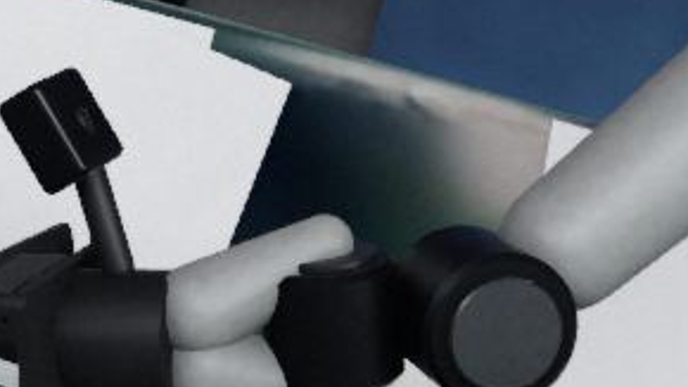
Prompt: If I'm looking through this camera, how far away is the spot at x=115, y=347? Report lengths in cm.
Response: 85.3 centimeters

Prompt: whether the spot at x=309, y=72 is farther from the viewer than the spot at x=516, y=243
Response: yep

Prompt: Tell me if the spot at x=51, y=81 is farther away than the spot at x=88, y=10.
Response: nope

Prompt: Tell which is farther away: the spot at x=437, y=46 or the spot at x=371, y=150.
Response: the spot at x=437, y=46

